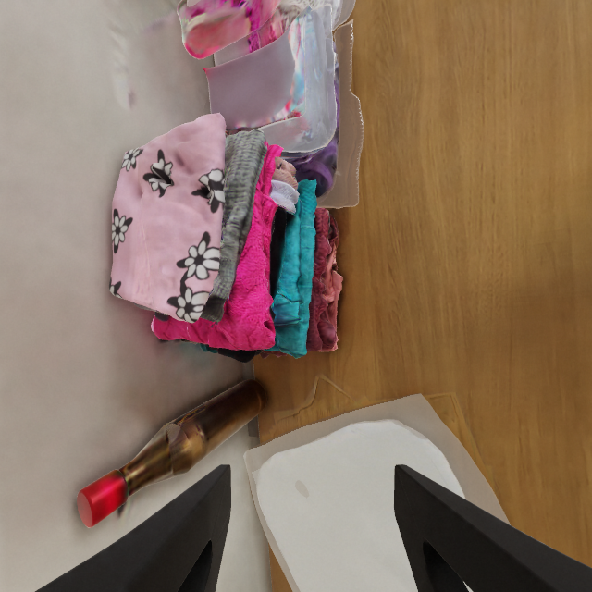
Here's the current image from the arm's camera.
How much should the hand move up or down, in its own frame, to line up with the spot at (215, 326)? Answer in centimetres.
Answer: 1.8 up
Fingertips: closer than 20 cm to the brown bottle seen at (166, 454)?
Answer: no
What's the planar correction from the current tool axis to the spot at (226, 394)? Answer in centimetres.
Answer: 10.5 to the left and 10.0 down
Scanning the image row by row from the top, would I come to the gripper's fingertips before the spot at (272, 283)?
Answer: no
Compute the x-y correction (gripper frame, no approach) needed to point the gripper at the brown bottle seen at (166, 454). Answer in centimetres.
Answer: 13.9 to the left and 11.8 down
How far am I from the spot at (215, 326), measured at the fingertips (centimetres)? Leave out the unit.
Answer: 18.0
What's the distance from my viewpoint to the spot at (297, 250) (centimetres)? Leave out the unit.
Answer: 24.0
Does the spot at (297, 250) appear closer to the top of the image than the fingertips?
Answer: yes
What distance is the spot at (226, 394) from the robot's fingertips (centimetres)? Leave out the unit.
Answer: 30.8
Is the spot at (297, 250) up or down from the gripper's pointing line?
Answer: up
